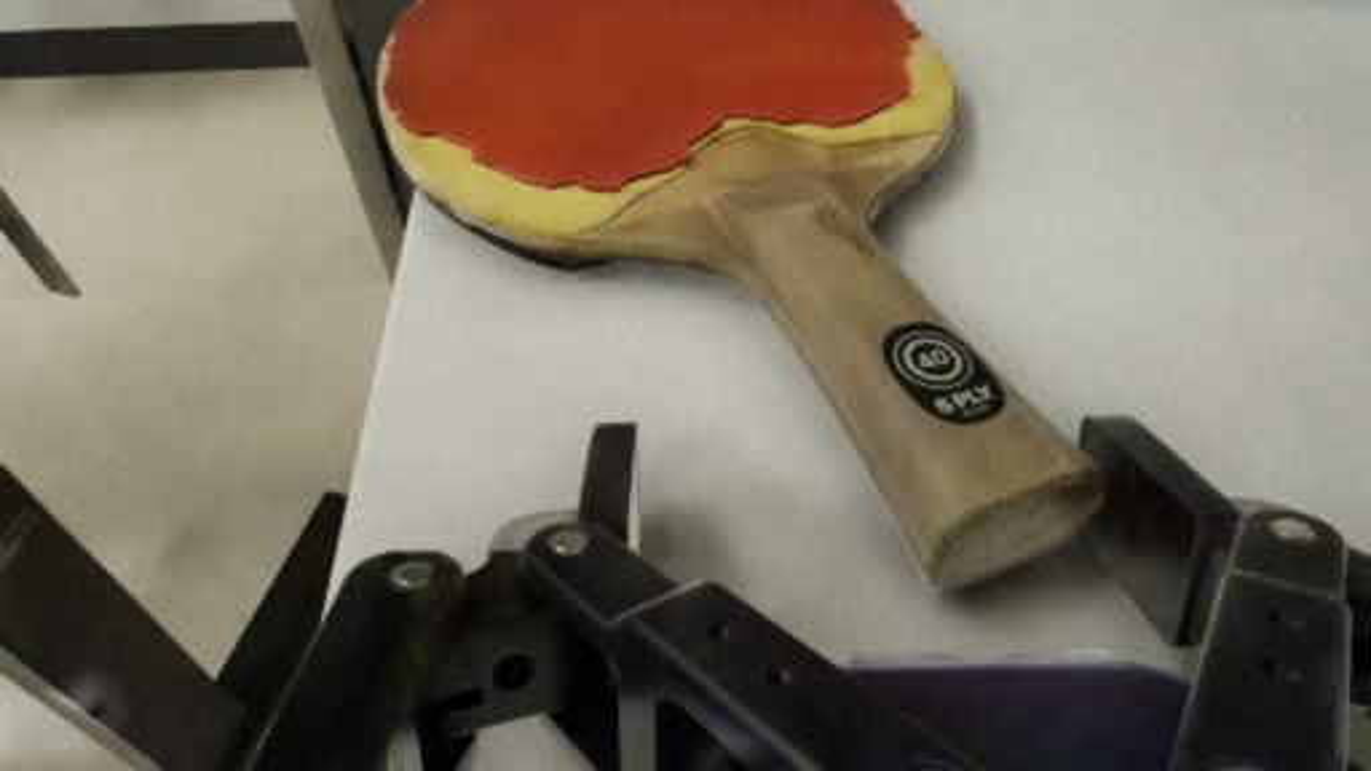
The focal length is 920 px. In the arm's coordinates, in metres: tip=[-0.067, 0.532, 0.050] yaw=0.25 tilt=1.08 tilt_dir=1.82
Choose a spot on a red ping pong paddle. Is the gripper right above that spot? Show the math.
Red ping pong paddle: pixel (780, 105)
Where the gripper would land: (844, 460)
Gap right in the image ≈ -0.004 m
Gap up in the image ≈ 0.101 m
Image right, in the arm's axes = (cos(yaw), sin(yaw)) = (cos(0.25), sin(0.25)) = (0.969, 0.247)
Image up, in the arm's axes = (-sin(yaw), cos(yaw)) = (-0.247, 0.969)
Move = gap right * image right + gap up * image up = -0.004 * (0.969, 0.247) + 0.101 * (-0.247, 0.969) = (-0.029, 0.097) m
New position = tip + move = (-0.067, 0.532) + (-0.029, 0.097) = (-0.096, 0.629) m
Length of the move = sqrt((-0.029)^2 + 0.097^2) = 0.101 m
Lined up (within 0.02 m)? 0.101 >= 0.02, so no
